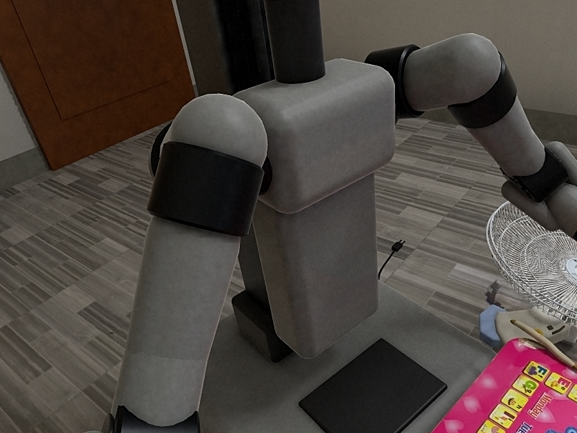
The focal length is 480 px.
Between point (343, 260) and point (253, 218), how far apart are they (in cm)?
14.3

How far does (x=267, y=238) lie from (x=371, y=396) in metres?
0.335

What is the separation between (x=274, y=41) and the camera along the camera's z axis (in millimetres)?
529

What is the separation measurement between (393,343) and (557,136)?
142.5 centimetres

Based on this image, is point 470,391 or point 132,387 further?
point 470,391

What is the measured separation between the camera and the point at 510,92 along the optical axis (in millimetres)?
587

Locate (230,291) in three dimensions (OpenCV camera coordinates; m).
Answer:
(-0.161, 0.214, 1.357)

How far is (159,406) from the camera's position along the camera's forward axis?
365 mm

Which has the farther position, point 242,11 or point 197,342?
point 242,11

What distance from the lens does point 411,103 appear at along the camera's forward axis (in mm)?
620

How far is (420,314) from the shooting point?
0.906 metres

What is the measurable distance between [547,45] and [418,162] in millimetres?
622

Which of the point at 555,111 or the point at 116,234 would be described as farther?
the point at 555,111

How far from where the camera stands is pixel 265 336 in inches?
32.50

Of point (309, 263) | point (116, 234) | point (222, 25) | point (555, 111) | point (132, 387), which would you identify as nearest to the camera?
point (132, 387)

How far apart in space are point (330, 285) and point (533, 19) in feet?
5.135

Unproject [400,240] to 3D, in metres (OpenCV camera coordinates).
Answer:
(0.342, 0.075, 1.434)

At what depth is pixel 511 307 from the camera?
1.159 m

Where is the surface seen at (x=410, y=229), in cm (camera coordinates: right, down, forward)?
(38.8, 4.3, 149.0)

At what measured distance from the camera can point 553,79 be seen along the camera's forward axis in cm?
176.1

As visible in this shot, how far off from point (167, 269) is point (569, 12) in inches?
71.38

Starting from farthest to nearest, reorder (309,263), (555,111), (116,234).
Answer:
(555,111)
(116,234)
(309,263)

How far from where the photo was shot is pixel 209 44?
0.607 meters
